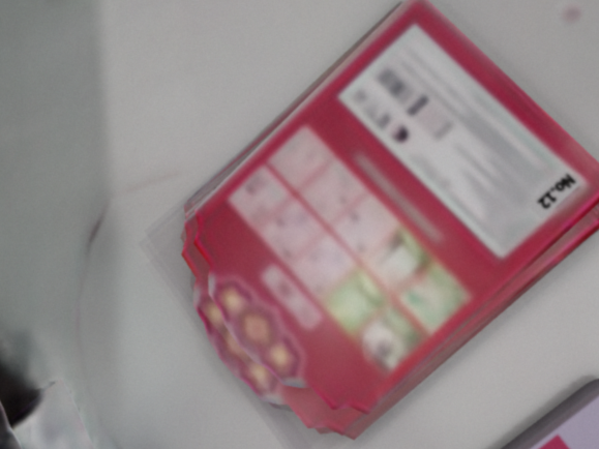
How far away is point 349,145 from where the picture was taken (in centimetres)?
23.4

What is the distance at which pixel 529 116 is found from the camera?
0.20m

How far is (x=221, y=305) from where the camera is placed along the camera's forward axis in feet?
0.84

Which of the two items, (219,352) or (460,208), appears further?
(219,352)

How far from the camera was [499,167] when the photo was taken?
0.21m

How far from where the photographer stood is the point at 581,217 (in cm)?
19.6

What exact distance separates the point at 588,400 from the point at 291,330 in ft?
0.47

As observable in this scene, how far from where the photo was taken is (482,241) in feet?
0.69

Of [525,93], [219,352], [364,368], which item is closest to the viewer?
[525,93]

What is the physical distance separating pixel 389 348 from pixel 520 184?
0.329ft

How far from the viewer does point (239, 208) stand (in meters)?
0.25

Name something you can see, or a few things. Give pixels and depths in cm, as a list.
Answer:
- red card packet [271, 252]: 24.7 cm

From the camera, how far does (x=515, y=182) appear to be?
20.6cm

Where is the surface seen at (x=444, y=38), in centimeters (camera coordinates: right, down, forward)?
(7.1, -9.2, 21.8)

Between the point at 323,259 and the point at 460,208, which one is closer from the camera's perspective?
the point at 460,208

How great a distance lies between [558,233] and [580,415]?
3.35 inches

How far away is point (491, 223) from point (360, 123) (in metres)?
0.08

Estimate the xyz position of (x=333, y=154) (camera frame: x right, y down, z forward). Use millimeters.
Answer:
(18, -35, 236)
